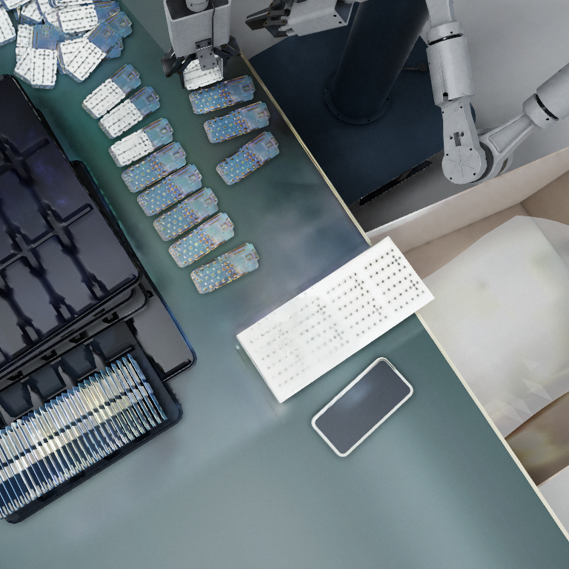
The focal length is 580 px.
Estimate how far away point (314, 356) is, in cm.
98.0
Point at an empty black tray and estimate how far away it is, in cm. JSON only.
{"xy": [36, 238], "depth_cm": 94.0}
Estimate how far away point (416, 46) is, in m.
1.696
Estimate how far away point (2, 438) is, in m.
0.926
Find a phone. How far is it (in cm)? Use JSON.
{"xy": [362, 403], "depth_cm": 97.4}
